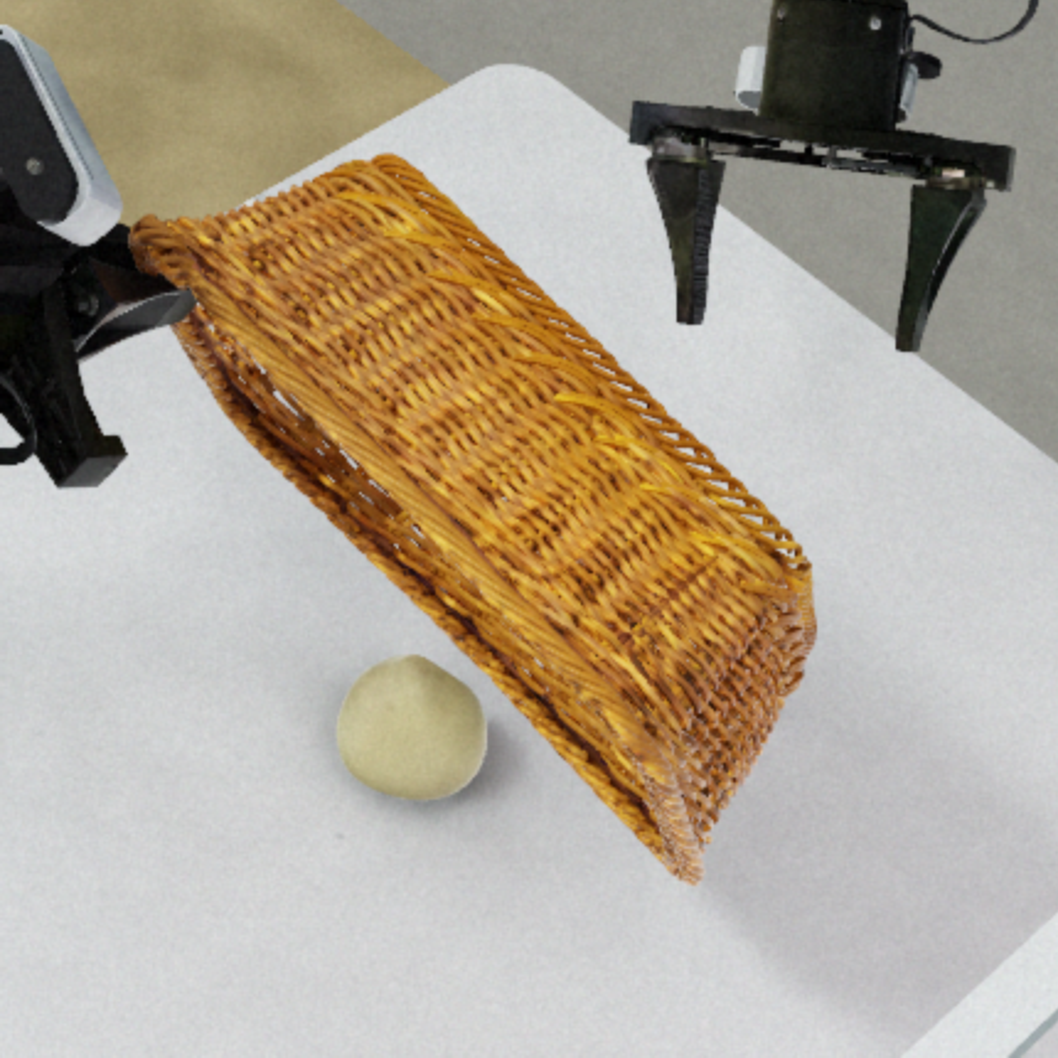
Estimate the pale yellow lumpy food near (389, 717)'s real width, not how big it looks in the image. (Unit: centimetres) Tell me briefly. About 6 cm across.
